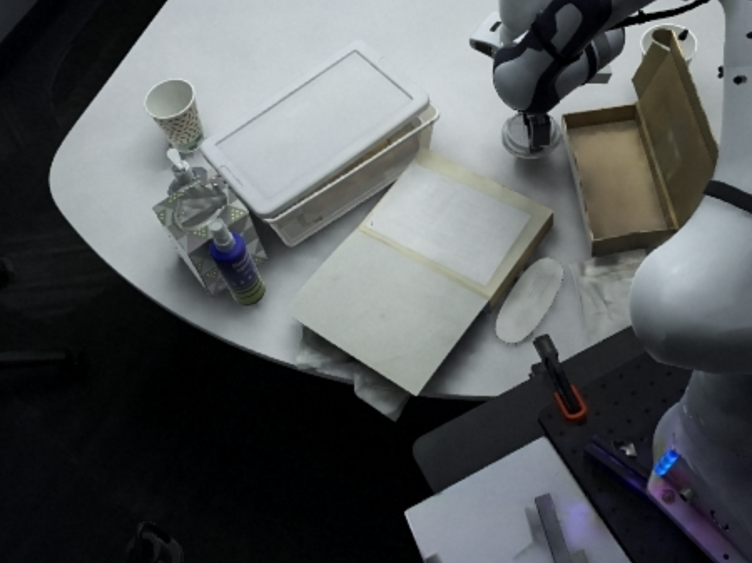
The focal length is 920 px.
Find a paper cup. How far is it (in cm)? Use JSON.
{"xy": [166, 107], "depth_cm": 161.5}
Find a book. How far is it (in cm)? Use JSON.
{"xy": [355, 293], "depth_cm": 135.5}
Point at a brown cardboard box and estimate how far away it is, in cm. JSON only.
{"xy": [660, 169], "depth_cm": 140.5}
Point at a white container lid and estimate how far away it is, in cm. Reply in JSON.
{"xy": [356, 81], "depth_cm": 150.0}
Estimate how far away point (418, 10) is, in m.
1.75
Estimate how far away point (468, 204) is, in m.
1.42
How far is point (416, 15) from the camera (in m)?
1.74
